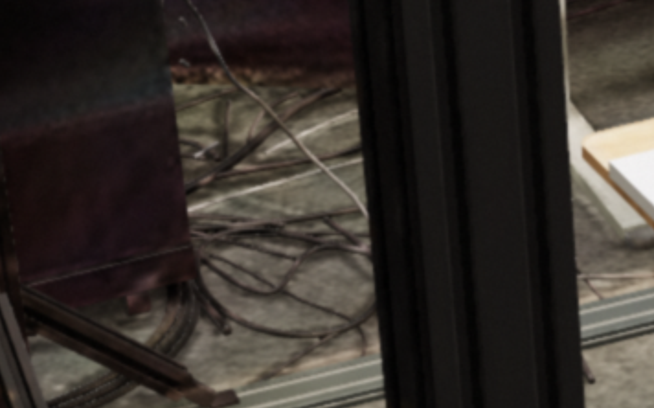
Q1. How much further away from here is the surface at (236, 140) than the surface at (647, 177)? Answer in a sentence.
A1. The additional distance from the camera to the surface at (236, 140), beyond the surface at (647, 177), is 1.62 m.

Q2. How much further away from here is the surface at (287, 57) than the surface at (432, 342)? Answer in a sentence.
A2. The additional distance from the camera to the surface at (287, 57), beyond the surface at (432, 342), is 3.33 m.

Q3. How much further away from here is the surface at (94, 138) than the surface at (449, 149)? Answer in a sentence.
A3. The additional distance from the camera to the surface at (94, 138), beyond the surface at (449, 149), is 2.69 m.

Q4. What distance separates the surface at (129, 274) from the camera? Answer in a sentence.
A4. The photo places the surface at (129, 274) at a depth of 4.40 m.

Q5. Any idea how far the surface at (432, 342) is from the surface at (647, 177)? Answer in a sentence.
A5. Taking depth into account, the surface at (432, 342) and the surface at (647, 177) are 1.65 m apart.

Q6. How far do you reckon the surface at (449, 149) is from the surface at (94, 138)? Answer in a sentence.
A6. The segment joining the surface at (449, 149) and the surface at (94, 138) has a length of 2.71 m.

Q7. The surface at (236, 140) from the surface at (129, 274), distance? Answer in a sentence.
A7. From the surface at (236, 140) to the surface at (129, 274) it is 0.54 m.

